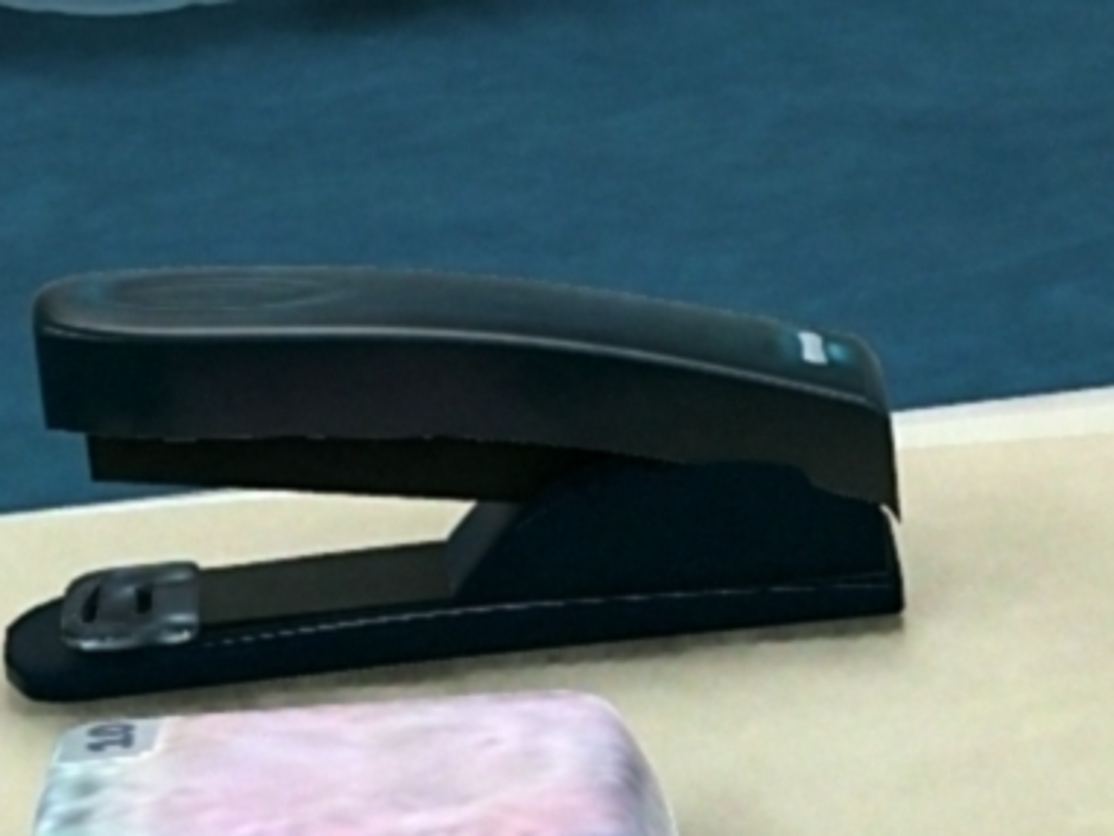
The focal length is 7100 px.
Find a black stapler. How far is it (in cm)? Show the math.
Location: (773, 445)
Edges: (125, 484), (891, 415)
Apparent size = √((891 − 125)² + (484 − 415)²) = 769 px
Actual size ≈ 10.4 cm
Distance from the camera = focal length × actual size / apparent size = 7100 × 10.4 / 769 = 96.0 cm
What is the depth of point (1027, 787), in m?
0.911
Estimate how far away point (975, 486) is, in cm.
101.0
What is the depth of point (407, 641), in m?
0.964
